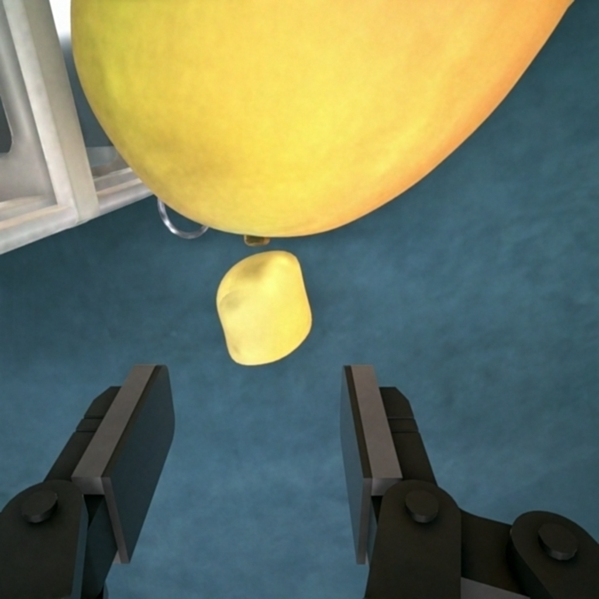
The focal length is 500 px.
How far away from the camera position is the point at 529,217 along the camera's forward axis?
0.179 m

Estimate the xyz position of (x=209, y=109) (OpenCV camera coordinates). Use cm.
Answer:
(-1.6, -3.4, 9.0)

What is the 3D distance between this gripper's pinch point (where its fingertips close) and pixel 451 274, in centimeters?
10.6

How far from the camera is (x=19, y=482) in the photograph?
0.268 metres

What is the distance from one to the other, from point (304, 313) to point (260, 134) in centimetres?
5.8

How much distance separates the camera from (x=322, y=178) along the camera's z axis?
0.098 m

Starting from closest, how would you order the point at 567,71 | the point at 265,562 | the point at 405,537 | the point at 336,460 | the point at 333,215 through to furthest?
the point at 405,537, the point at 333,215, the point at 567,71, the point at 336,460, the point at 265,562

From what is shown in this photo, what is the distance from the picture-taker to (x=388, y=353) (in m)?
0.207

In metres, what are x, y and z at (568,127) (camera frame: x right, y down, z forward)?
(0.090, -0.057, 0.167)

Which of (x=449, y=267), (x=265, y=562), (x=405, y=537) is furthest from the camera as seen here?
(x=265, y=562)

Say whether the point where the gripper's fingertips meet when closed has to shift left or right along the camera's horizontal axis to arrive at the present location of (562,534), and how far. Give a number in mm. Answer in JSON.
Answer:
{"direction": "right", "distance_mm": 48}

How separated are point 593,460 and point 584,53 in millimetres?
158

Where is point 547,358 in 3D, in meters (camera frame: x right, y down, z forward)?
(0.098, 0.023, 0.197)

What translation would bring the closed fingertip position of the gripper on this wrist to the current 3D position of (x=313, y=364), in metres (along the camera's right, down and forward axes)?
(0.016, 0.002, 0.097)

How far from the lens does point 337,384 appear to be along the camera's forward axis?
216 millimetres

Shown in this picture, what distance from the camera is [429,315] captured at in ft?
0.650

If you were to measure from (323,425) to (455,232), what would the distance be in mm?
102

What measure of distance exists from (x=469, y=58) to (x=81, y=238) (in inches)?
6.69

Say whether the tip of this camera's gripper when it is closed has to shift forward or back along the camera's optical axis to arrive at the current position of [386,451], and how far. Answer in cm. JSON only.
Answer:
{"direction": "back", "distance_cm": 2.8}

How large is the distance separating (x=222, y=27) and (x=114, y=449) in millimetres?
76

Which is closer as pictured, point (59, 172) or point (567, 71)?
point (59, 172)

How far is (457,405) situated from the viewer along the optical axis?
211 mm

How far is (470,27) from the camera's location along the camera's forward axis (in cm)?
9.2

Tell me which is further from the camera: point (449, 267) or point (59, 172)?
point (449, 267)

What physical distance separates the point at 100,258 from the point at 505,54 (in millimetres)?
171

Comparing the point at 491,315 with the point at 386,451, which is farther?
the point at 491,315

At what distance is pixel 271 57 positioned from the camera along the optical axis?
0.277 ft
